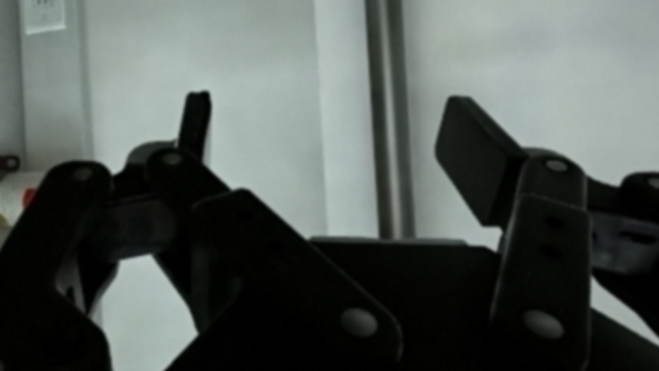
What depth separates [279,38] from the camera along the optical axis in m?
0.602

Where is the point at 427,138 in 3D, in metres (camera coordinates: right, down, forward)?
(0.044, -0.023, 0.262)

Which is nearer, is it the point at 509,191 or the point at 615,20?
the point at 509,191

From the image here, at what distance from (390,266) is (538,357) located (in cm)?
2.6

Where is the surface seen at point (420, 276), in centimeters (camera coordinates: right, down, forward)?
(1.4, 1.5, 9.7)

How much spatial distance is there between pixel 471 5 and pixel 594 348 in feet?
0.636

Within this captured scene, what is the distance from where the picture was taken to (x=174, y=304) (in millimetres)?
673

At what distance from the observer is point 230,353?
0.078 meters

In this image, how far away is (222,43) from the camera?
0.618 metres

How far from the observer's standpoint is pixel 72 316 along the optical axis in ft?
0.245

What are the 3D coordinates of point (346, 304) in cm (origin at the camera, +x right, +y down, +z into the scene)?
(0.2, 1.7, 7.9)

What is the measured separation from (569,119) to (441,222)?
7.0 centimetres

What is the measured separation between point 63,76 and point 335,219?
1.775 ft

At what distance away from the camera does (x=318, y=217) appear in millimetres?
618

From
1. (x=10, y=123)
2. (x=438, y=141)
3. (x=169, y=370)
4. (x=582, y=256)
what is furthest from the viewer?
(x=10, y=123)

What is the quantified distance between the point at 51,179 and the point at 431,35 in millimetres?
199

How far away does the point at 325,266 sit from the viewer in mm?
85

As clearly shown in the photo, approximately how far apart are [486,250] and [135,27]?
2.109 ft

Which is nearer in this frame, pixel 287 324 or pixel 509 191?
pixel 287 324

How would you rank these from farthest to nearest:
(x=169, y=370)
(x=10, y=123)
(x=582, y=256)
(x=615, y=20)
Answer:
(x=10, y=123)
(x=615, y=20)
(x=582, y=256)
(x=169, y=370)

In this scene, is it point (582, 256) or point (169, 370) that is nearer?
point (169, 370)

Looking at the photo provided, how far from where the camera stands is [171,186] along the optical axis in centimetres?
10.4

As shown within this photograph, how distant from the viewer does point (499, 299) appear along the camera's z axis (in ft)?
0.284
